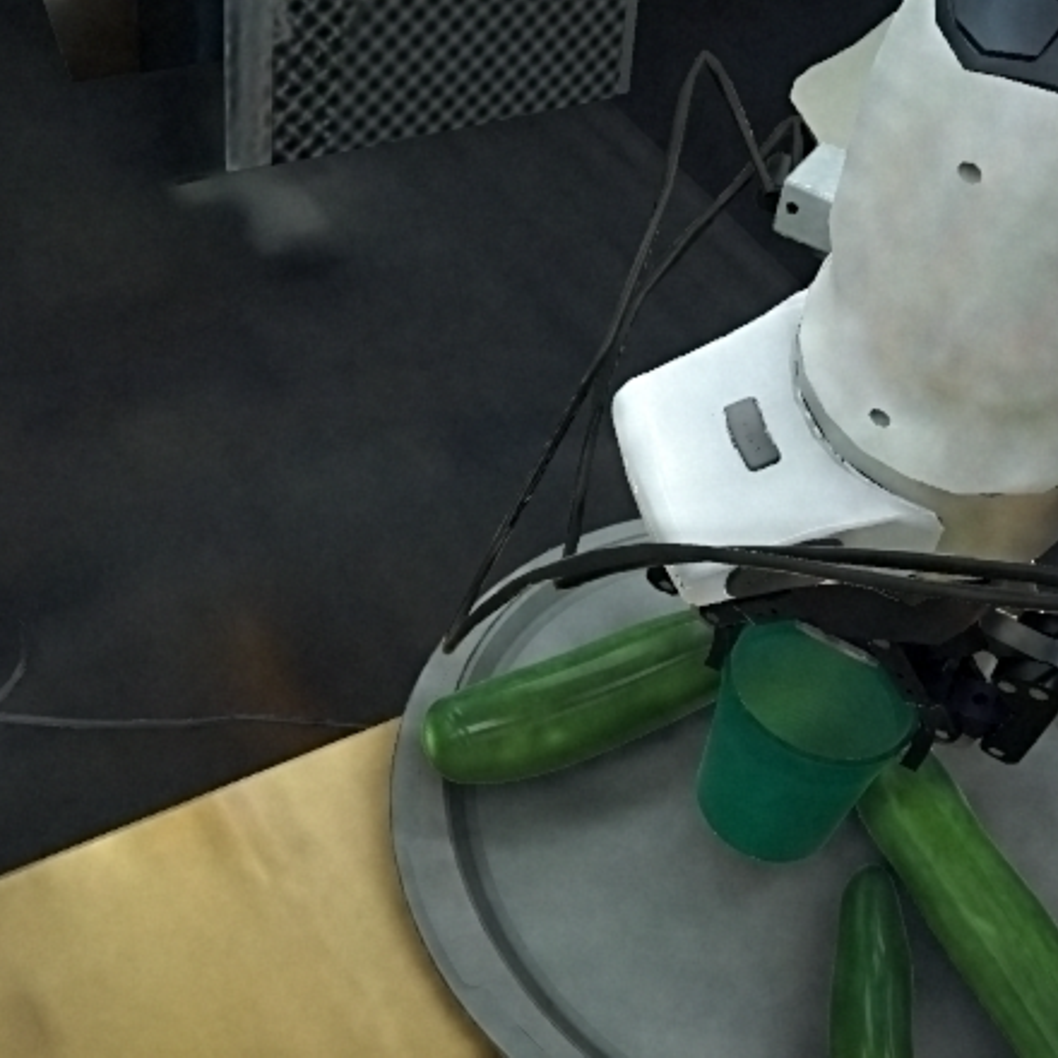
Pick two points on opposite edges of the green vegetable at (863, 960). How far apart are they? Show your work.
True size ≈ 2.8 cm
Edge pixels: (834, 960), (910, 960)
Apparent size = 910 − 834 = 76 px
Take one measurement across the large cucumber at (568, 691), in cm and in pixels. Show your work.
True size ≈ 4.4 cm
Edge pixels: (555, 655), (593, 757)
Apparent size = √((593 − 555)² + (757 − 655)²) = 109 px
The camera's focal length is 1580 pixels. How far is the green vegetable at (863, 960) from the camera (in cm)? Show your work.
Depth = focal length × true size / apparent size = 1580 × 2.8 / 76 = 58.2 cm
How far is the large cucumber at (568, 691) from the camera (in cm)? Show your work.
Depth = focal length × true size / apparent size = 1580 × 4.4 / 109 = 63.8 cm
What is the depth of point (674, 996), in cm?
60.0
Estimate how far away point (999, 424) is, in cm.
36.6
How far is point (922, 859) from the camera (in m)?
0.628
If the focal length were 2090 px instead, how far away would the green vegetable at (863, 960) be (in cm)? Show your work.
Depth = focal length × true size / apparent size = 2090 × 2.8 / 76 = 77.0 cm
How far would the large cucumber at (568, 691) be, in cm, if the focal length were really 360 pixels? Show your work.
Depth = focal length × true size / apparent size = 360 × 4.4 / 109 = 14.5 cm
